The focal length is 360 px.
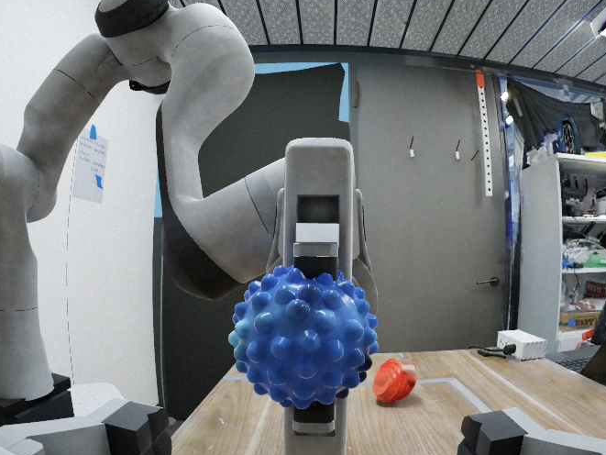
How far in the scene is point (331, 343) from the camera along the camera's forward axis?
0.12 meters

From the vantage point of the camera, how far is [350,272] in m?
0.19

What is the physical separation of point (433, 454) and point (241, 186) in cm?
39.2

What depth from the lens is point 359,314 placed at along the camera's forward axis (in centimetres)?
13.4

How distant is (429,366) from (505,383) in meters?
0.19

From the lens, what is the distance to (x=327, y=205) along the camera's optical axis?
193mm

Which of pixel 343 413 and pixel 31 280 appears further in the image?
pixel 31 280

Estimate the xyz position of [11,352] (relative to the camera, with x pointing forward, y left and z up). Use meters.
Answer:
(0.394, 0.443, -0.189)

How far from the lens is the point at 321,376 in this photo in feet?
0.40

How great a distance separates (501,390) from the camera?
54.0 centimetres

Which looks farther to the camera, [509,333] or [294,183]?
[509,333]

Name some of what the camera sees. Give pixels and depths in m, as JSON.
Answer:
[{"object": "blue spiky ball", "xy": [328, 318], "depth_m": 0.121}]

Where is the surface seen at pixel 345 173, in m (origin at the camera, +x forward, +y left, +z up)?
(0.186, -0.022, 0.028)

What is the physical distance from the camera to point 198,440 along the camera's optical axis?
0.41 meters

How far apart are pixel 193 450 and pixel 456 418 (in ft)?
1.25

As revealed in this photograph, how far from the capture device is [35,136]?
1.477ft

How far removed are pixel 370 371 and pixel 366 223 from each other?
4.517ft

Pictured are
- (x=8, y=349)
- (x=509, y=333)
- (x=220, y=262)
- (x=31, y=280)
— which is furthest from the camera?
(x=509, y=333)
